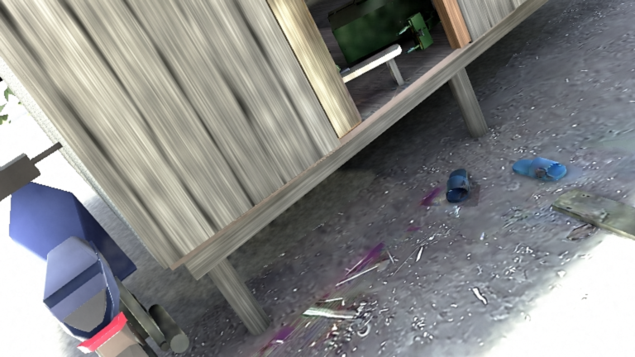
**Need the closer of the wood offcut at pixel column 593, row 214 and the low wooden bench at pixel column 393, row 50 to the camera.**
wood offcut

**What distance is the spot at column 576, row 76 from the camera at, in cm? Just the number.**
290

**Looking at this photo, is the spot at column 594, row 38 or the spot at column 169, row 184 farther from where the picture was taken?**
spot at column 594, row 38

**Could you work out the distance between the spot at column 409, row 68 and the low wooden bench at pixel column 393, row 50, in cm? Just the number.**
24

**Need to know if the blue slipper at pixel column 546, row 168 is further from the camera than the spot at column 625, row 276. Answer yes or no.**
yes

**Say whether the spot at column 409, row 68 is located less than 200 cm from the camera that shot this. Answer yes or no.**
no

**Camera distance of the spot at column 208, row 349, in cm? Just the number.**
246

